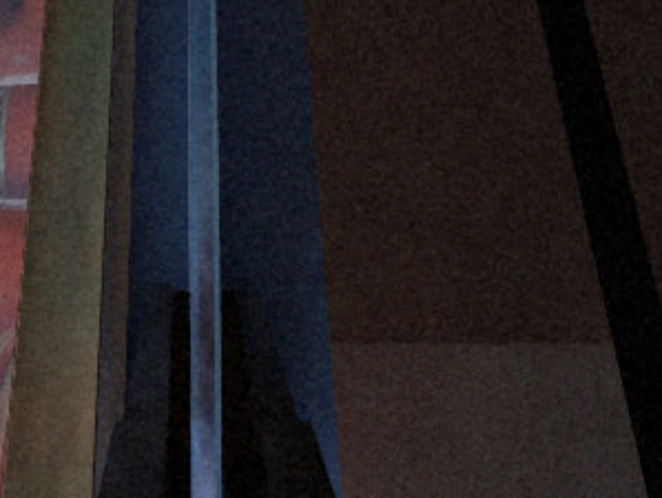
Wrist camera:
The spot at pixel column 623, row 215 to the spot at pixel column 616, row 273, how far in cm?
5.5 cm
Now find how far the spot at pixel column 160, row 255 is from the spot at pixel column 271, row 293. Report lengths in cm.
2.5 cm
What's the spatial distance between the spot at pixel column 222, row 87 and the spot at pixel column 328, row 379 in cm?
7.3 cm
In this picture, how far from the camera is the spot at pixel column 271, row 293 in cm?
17.1 cm
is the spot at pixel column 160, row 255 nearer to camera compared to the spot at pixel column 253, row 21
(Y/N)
Y
